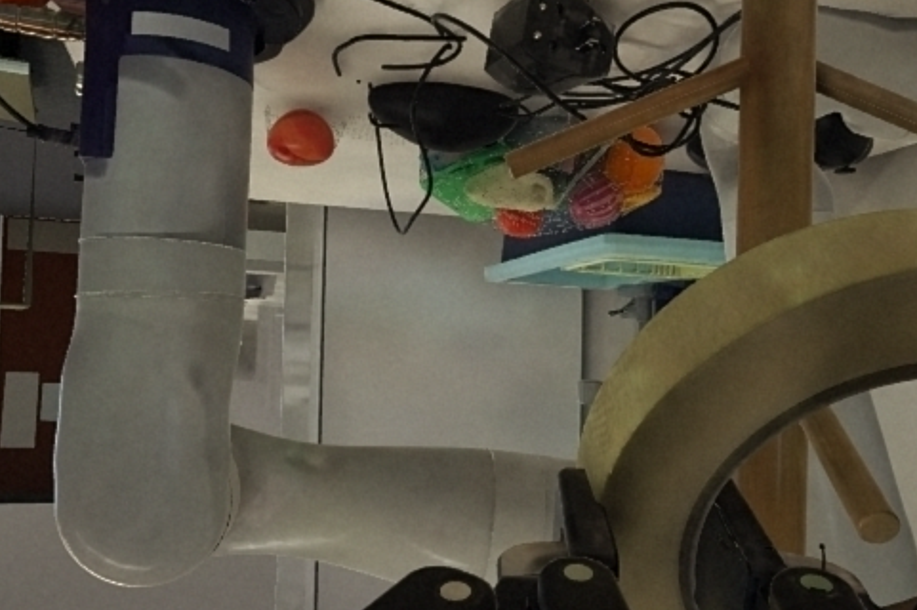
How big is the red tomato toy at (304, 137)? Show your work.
True size: about 5.8 cm
Opposite edges: (267, 137), (333, 137)
Size in pixels = 333 - 267 = 66 px
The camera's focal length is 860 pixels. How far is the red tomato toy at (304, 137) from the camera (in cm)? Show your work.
Distance = focal length * true size / size in pixels = 860 * 5.8 / 66 = 75.6 cm
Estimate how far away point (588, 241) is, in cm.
94.7
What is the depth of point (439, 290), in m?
1.402
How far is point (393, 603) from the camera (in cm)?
11.4
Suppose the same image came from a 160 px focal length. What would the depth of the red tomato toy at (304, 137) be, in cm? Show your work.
Distance = focal length * true size / size in pixels = 160 * 5.8 / 66 = 14.1 cm
